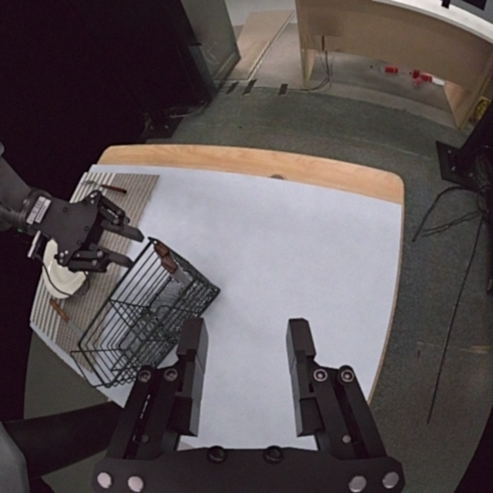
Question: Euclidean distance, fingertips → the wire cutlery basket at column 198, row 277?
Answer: 19.3 cm

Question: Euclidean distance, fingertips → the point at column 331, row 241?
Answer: 31.2 cm

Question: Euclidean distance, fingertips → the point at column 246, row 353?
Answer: 27.8 cm

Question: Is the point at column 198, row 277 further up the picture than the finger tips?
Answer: yes

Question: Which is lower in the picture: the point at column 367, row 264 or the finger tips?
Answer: the finger tips

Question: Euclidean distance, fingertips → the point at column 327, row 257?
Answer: 29.9 cm

